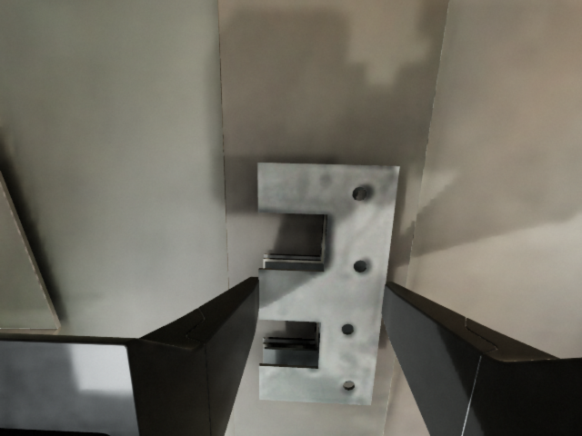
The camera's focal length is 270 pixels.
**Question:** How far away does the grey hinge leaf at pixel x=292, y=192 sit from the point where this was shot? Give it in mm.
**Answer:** 94

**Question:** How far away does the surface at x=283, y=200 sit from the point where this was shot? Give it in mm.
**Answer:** 95

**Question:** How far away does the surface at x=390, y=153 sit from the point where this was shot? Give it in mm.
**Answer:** 108

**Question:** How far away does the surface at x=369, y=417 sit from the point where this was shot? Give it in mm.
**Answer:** 144

